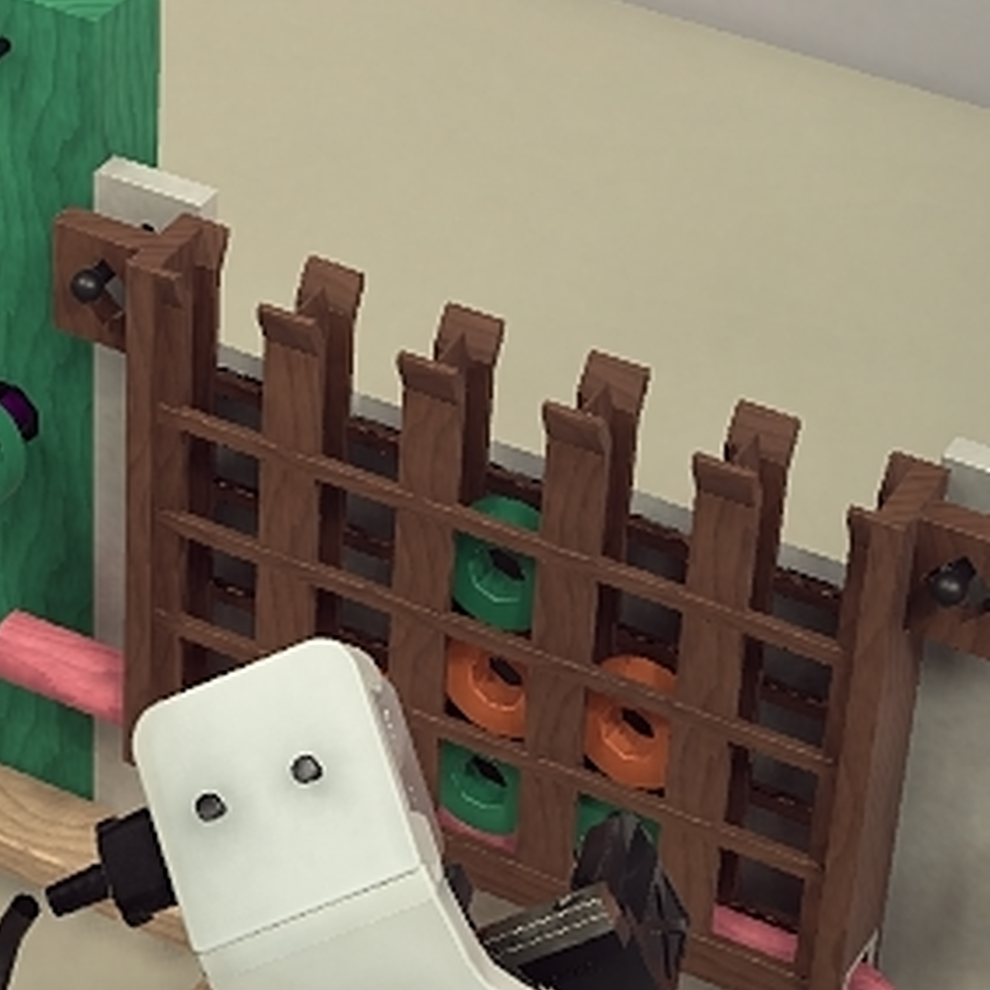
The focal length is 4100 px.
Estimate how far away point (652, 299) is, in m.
1.272
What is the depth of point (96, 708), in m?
1.001
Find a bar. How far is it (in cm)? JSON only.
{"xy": [82, 680], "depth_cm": 100.0}
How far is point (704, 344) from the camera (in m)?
1.251
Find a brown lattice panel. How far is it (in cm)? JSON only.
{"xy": [435, 453], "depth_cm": 89.9}
